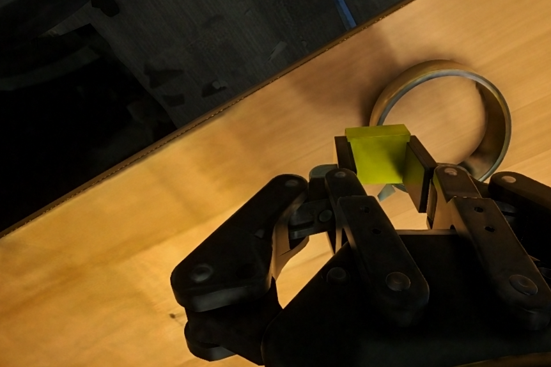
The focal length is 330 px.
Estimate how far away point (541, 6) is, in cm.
19.7
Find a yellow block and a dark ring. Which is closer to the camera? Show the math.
Yellow block: at (367, 146), depth ≈ 15.8 cm
Dark ring: at (490, 148), depth ≈ 22.1 cm
Depths: 15.8 < 22.1
Closer to the camera: yellow block
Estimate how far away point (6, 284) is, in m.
0.296
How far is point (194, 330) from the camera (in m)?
0.084
